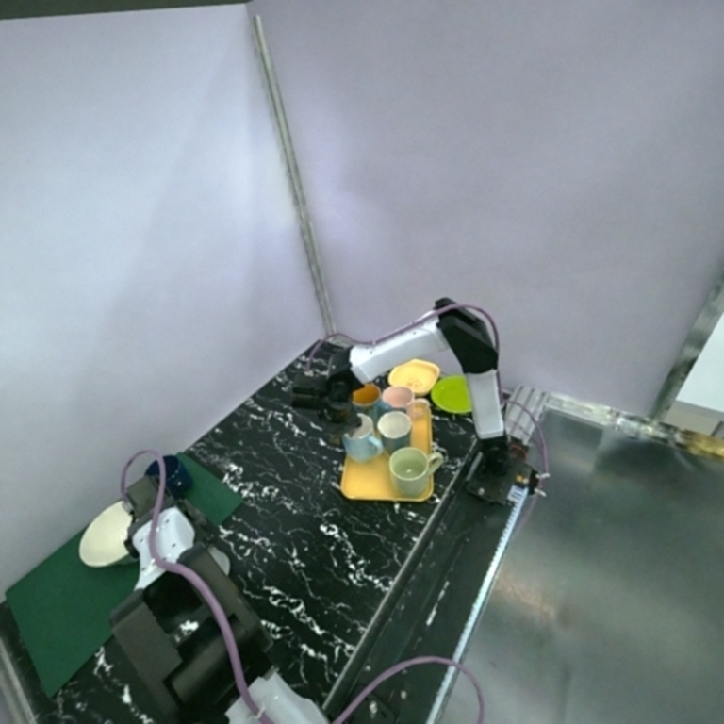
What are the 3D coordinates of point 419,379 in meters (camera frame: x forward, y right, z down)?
(1.169, 0.181, 0.055)

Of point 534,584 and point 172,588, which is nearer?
point 172,588

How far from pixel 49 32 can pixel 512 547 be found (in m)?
1.293

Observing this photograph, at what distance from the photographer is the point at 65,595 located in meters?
0.799

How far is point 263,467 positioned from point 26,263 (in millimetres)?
672

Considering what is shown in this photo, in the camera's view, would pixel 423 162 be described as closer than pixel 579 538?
No

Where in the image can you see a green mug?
[404,461]

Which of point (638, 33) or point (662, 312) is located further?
point (662, 312)

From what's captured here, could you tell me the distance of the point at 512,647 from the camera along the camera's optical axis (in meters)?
0.624

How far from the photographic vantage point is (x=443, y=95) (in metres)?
0.793

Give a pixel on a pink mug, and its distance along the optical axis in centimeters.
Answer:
(401,394), 105.0 centimeters

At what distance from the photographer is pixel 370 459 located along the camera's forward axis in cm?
96.0

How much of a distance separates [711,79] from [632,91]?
0.336ft

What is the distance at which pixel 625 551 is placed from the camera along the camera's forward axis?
71.1 centimetres

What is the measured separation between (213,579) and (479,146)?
3.010ft

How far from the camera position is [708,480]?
792 mm

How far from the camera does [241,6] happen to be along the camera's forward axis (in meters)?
0.908

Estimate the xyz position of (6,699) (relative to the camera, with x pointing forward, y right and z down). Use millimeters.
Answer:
(695, -673, 639)

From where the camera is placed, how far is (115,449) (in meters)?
0.947
